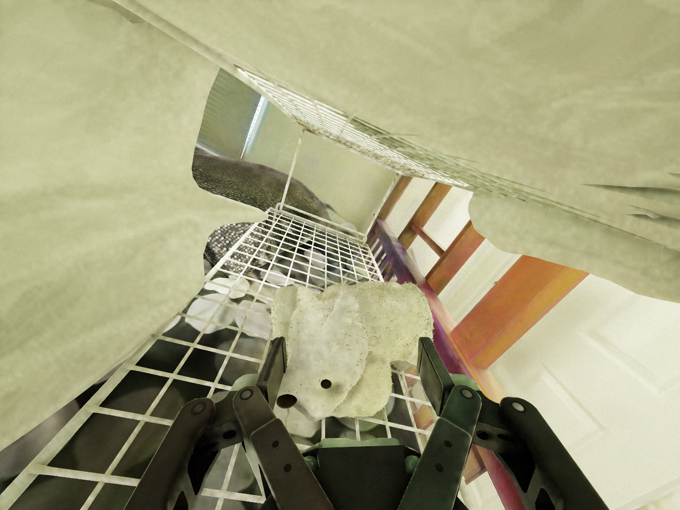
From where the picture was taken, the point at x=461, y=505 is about 7 centimeters away.
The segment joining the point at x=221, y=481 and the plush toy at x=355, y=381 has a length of 20 centimeters.
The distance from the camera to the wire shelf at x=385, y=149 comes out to 28 centimeters.
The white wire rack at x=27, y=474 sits 10 centimeters from the camera.
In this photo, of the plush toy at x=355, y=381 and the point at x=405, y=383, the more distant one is the point at x=405, y=383.
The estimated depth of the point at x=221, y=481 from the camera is 23 centimeters.
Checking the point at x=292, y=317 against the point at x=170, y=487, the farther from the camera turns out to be the point at x=292, y=317.
